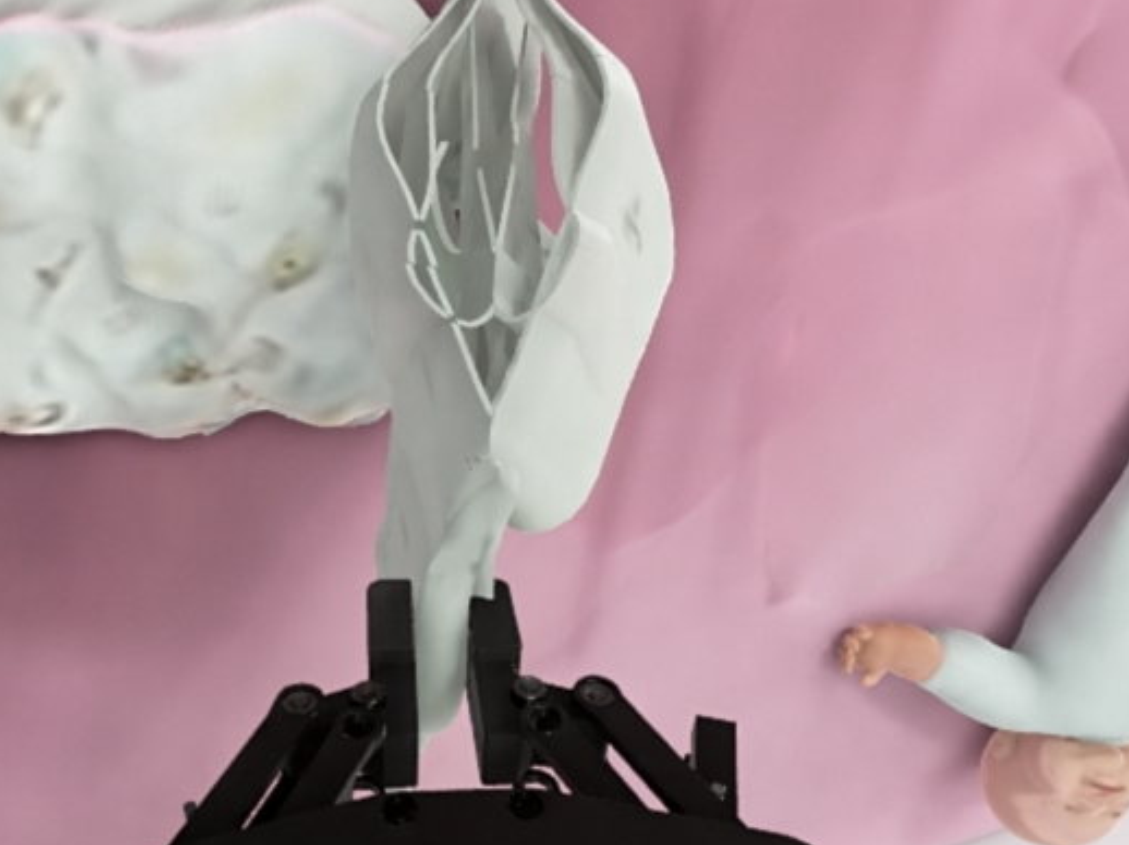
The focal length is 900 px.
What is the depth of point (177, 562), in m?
0.400
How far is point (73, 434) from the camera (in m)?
0.350
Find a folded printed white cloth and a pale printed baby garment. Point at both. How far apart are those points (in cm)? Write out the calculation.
Folded printed white cloth: at (14, 129), depth ≈ 25.8 cm
Pale printed baby garment: at (452, 120), depth ≈ 26.3 cm
Offset in the image plane ≈ 12.6 cm
Depth offset = 26.3 - 25.8 = 0.5 cm
Total distance = sqrt(offset in the image plane^2 + depth offset^2) = sqrt(12.6^2 + 0.5^2) = 12.6 cm
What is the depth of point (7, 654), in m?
0.396
